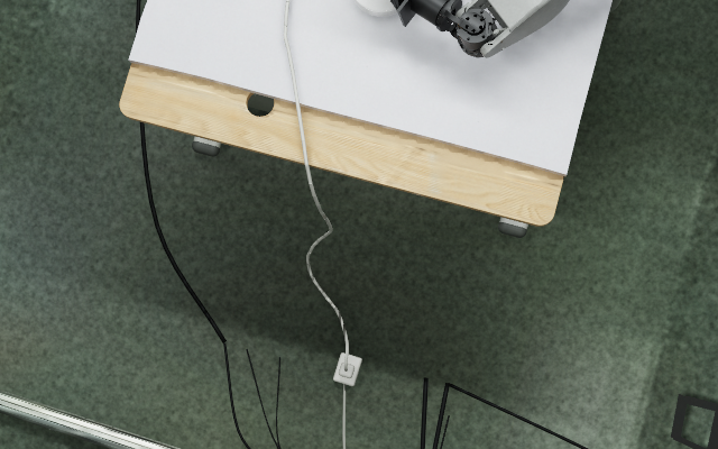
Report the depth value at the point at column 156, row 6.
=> Maybe 231 cm.
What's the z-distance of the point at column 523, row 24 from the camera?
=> It's about 211 cm away.
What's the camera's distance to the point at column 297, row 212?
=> 285 cm from the camera.
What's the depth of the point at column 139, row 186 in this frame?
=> Close to 287 cm.
